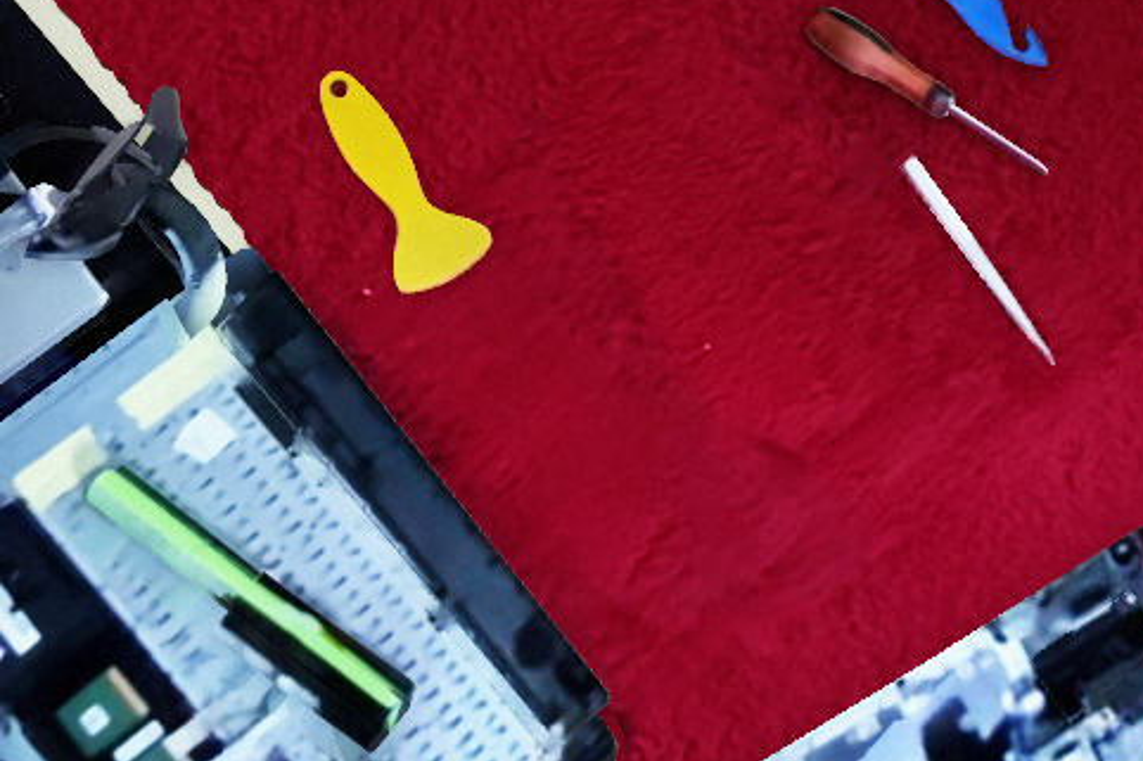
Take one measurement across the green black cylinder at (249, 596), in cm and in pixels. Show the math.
Actual size ≈ 4.0 cm
Opposite edges: (218, 639), (267, 573)
Size in the image = sqrt((267 - 218)^2 + (639 - 573)^2) = 82 px
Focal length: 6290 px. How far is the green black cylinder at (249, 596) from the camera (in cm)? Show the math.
Depth = focal length * actual size / size in the image = 6290 * 4.0 / 82 = 306.8 cm
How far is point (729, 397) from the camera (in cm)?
306.3
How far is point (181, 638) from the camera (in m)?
3.039
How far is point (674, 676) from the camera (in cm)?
301.5
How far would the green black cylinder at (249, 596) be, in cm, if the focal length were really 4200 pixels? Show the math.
Depth = focal length * actual size / size in the image = 4200 * 4.0 / 82 = 204.9 cm
